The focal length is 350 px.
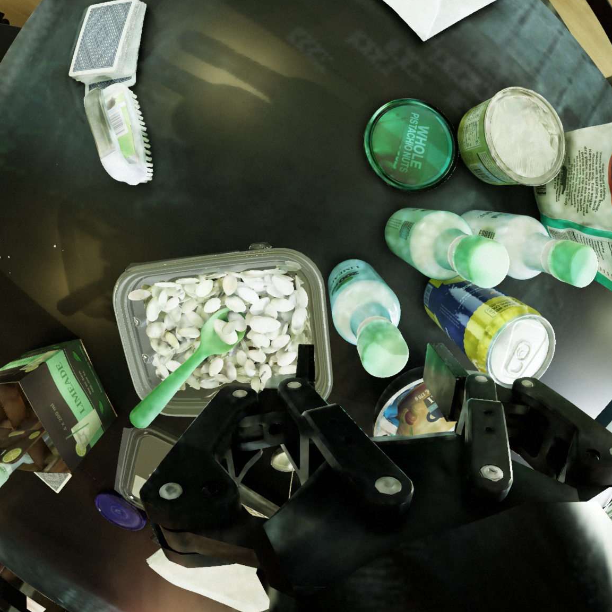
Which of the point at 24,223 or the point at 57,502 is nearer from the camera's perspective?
the point at 24,223

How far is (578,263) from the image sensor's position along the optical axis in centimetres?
15.6

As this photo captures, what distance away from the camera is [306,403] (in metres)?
0.108

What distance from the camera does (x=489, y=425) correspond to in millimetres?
87

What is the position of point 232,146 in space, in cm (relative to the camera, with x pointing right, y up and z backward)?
(-6.7, 14.6, -29.8)

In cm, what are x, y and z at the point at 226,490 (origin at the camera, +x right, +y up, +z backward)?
(-1.8, -4.2, -7.1)

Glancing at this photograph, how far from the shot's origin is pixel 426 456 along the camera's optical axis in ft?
0.281

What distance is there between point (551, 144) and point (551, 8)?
0.629 m

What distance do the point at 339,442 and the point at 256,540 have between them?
3.2 centimetres

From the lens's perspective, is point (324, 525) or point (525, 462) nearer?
point (324, 525)

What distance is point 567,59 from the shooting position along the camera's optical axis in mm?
249

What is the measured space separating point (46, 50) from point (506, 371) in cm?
55.7

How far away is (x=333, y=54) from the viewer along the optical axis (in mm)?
269

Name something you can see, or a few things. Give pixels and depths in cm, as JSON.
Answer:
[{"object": "bottle", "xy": [354, 287], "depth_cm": 23.1}, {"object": "white scrubbing brush", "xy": [114, 143], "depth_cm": 23.8}]

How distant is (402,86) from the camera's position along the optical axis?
0.276m

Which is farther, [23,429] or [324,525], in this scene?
[23,429]

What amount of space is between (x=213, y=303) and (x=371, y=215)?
162 millimetres

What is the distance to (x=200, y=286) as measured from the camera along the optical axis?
0.289 metres
